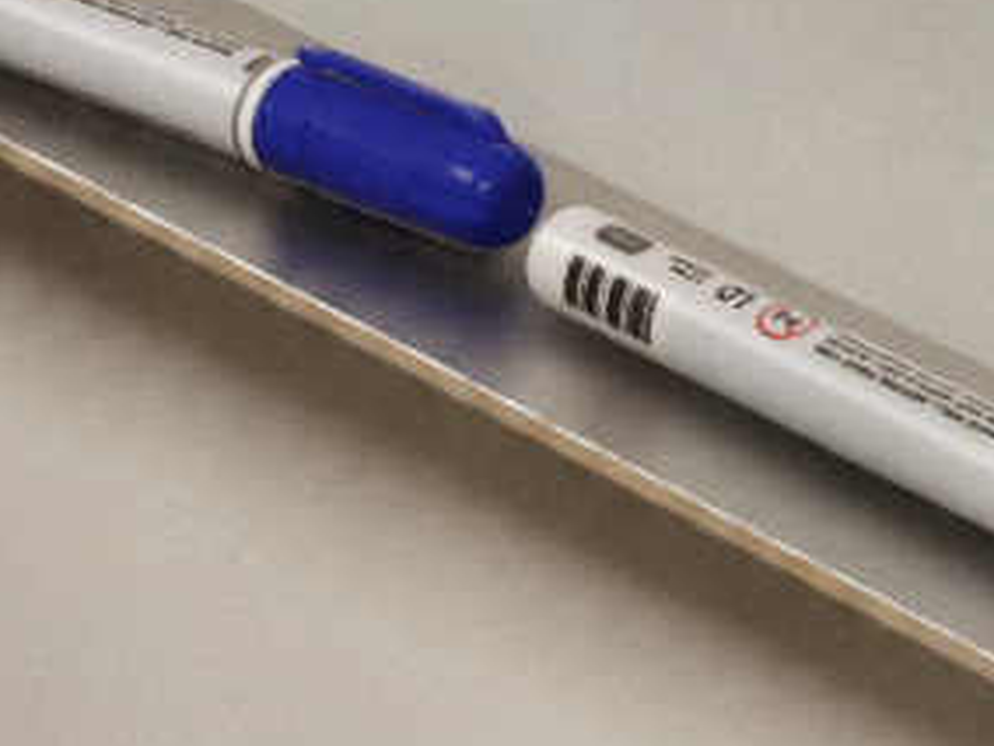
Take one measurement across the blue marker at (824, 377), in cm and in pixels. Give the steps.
True size ≈ 1.5 cm
Endpoints: (795, 433), (848, 332)
Size in the image = √((848 - 795)² + (433 - 332)²) = 114 px
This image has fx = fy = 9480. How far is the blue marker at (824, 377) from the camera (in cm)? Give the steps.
Distance = focal length × true size / size in the image = 9480 × 1.5 / 114 = 124.7 cm
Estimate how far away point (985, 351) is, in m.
1.231
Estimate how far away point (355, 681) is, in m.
1.402
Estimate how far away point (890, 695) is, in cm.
131.2
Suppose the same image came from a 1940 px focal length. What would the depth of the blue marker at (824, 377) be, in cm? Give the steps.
Distance = focal length × true size / size in the image = 1940 × 1.5 / 114 = 25.5 cm
